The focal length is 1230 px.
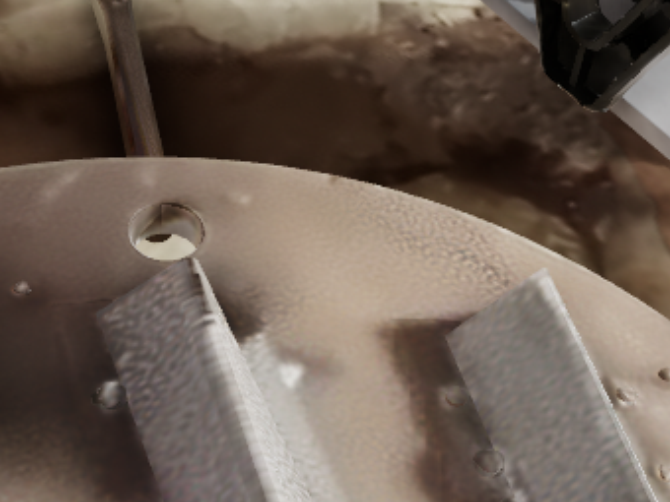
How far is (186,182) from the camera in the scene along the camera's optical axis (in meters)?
0.290

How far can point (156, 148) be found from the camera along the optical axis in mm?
379

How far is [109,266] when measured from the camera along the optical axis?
27.2 centimetres

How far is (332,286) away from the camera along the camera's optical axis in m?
0.276

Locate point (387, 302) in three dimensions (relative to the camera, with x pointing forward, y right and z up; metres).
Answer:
(0.275, 0.012, -0.012)

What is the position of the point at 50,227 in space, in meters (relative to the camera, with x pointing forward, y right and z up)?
(0.276, -0.064, 0.005)

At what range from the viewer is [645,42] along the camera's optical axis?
0.634ft

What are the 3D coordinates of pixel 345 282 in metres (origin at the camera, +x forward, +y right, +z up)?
(0.277, 0.002, -0.007)

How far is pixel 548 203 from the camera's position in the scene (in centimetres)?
40.9

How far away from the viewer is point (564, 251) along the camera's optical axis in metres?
0.397

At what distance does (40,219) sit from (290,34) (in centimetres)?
18.9

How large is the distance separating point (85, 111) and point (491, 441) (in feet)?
0.688

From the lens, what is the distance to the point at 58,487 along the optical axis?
0.237 m

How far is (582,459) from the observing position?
0.790 feet
